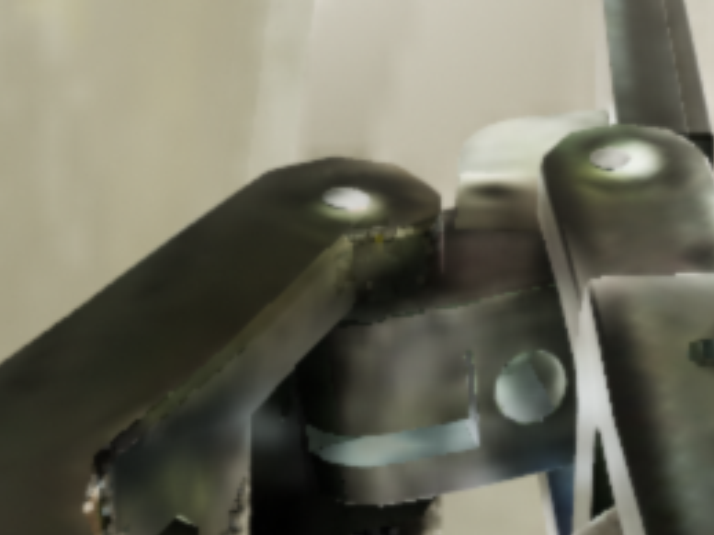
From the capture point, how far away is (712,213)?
0.12 metres

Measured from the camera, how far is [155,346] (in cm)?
10.4

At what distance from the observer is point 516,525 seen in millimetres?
263

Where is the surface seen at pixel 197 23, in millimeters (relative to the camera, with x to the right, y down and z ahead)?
(-22, -34, 248)

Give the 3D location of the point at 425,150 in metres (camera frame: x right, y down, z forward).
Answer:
(0.010, -0.018, 0.266)

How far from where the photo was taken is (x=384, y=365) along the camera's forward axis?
11.9 cm

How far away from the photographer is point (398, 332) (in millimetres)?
118

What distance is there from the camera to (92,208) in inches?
9.68

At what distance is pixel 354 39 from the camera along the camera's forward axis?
26.1 cm

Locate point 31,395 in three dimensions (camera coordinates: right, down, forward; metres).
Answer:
(-0.018, 0.007, 0.101)

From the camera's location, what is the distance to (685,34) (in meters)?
0.14

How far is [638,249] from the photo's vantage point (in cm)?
11.2
